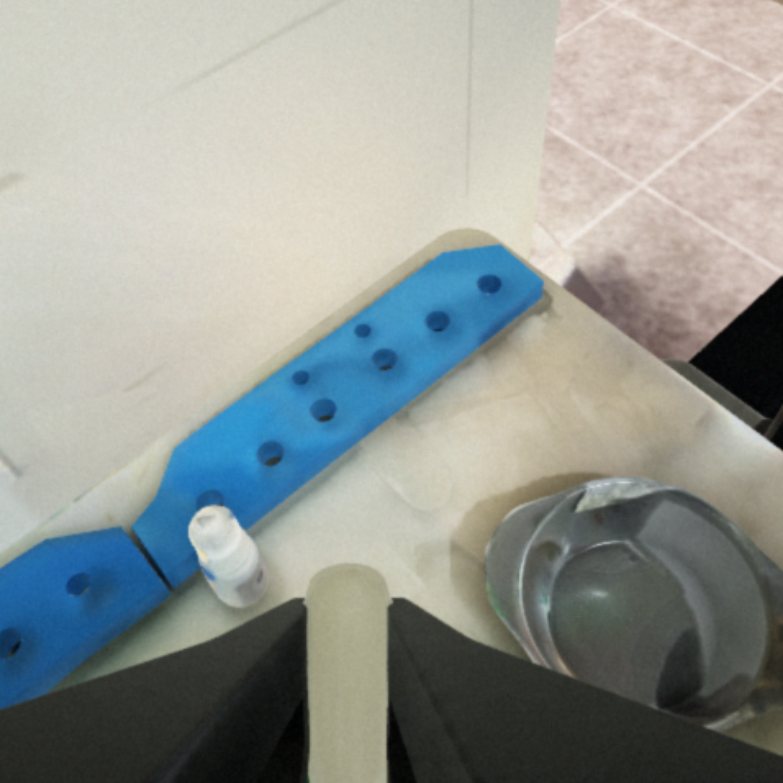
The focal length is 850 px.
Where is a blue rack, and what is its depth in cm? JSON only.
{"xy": [261, 420], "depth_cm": 36.9}
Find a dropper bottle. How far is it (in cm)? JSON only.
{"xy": [239, 580], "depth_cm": 31.3}
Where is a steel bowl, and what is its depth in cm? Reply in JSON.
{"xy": [639, 580], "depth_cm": 32.9}
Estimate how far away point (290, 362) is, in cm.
38.6
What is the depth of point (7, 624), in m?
0.322
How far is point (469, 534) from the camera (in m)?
0.347
